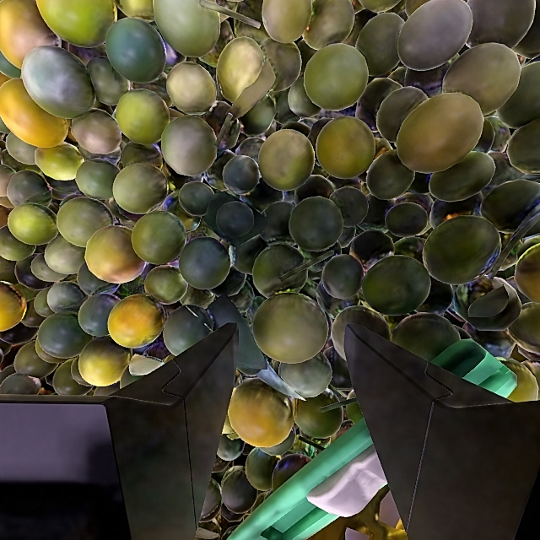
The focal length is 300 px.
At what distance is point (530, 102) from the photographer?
10.2 centimetres

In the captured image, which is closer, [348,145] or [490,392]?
[490,392]

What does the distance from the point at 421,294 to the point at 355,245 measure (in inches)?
1.30

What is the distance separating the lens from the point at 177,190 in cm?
13.5

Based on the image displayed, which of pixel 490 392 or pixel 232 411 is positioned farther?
pixel 232 411

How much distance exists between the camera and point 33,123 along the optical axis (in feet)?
0.398

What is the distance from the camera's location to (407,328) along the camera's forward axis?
106mm

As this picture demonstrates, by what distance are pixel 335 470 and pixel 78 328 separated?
0.123m

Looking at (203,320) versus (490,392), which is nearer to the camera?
(490,392)

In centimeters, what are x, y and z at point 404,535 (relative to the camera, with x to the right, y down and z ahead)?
(5.7, 11.2, 12.7)

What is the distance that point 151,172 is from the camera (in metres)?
0.120

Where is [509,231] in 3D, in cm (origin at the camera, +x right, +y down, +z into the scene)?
(8.2, -1.3, 10.4)

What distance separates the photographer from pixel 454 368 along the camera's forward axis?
0.297ft

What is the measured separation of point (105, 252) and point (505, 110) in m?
0.159

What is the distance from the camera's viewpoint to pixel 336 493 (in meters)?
0.102

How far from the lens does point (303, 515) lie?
12.3 cm

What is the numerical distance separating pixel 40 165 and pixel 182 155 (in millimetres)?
77
